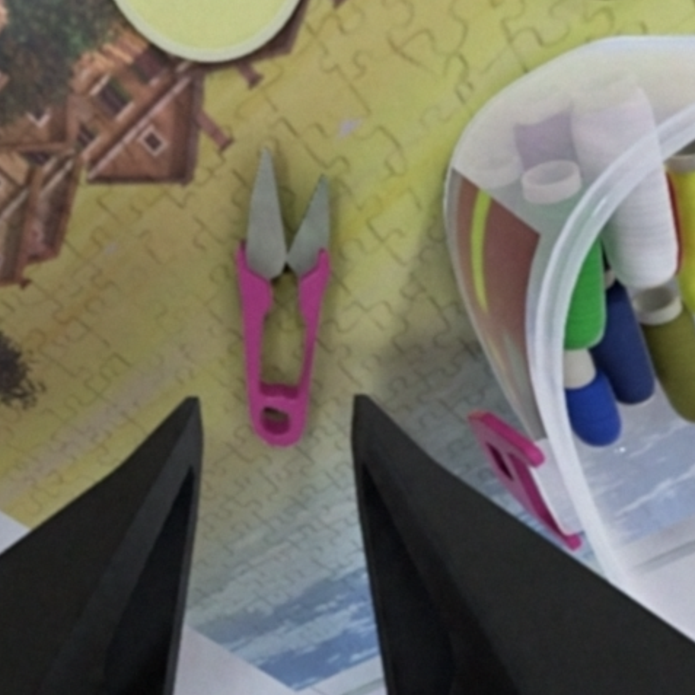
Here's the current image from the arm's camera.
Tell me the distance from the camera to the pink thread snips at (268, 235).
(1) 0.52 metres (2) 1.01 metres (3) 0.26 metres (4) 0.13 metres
(4) 0.13 metres
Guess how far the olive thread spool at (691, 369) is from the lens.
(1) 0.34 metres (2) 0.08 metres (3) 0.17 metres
(3) 0.17 metres
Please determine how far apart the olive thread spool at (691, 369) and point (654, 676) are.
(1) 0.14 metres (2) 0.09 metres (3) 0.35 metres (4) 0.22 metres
(1) 0.14 metres
